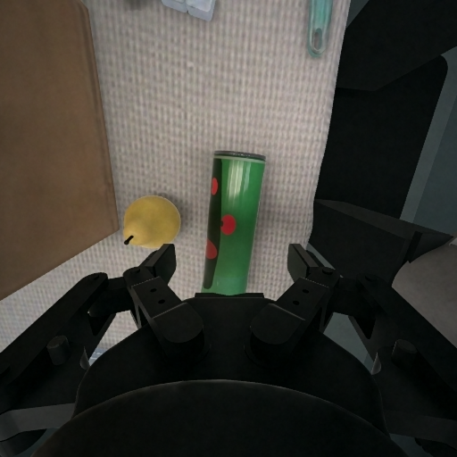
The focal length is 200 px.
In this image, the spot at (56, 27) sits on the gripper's left.
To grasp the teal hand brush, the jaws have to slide right.
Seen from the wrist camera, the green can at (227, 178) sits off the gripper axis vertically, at 49 mm up.
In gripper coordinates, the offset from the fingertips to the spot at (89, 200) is 184 mm to the left, 21 mm up and 106 mm forward.
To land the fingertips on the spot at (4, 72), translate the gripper 183 mm to the left, 135 mm up and 43 mm forward.
